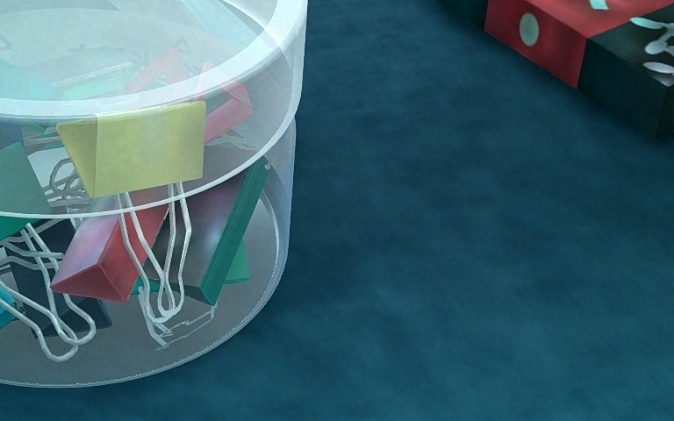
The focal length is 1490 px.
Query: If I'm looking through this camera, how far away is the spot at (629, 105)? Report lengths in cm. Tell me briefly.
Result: Roughly 39.4 cm from the viewpoint.
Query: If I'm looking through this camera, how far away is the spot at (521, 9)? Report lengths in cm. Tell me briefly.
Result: Roughly 41.4 cm from the viewpoint.
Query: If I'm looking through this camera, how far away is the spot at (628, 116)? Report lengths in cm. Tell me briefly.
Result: Roughly 39.5 cm from the viewpoint.
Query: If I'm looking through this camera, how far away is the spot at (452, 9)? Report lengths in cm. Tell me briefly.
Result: Roughly 43.8 cm from the viewpoint.
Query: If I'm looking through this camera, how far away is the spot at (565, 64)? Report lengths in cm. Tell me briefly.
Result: Roughly 40.8 cm from the viewpoint.
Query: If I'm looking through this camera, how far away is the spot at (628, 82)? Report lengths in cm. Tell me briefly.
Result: Roughly 39.1 cm from the viewpoint.
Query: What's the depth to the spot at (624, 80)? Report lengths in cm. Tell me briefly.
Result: Close to 39.2 cm.
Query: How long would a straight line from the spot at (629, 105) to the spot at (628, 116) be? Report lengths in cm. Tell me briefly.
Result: Approximately 0.3 cm.
